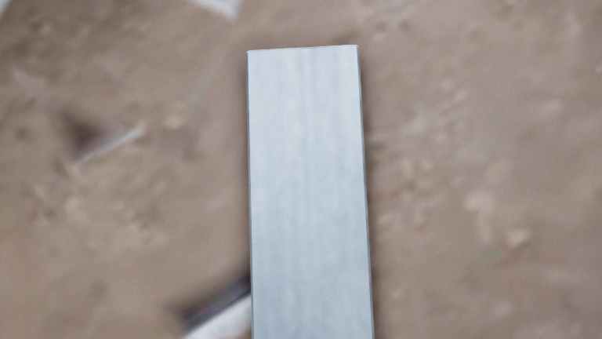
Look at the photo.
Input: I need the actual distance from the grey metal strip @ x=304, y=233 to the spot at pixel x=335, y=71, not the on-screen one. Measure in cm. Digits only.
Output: 3.4
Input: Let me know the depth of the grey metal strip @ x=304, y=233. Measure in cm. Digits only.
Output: 13.9
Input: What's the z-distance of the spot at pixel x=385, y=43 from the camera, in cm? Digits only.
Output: 14.9
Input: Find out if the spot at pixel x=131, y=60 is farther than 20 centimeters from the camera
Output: no
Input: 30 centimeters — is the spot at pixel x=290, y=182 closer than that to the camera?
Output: yes
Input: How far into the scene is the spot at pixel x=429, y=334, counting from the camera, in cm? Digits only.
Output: 13.7
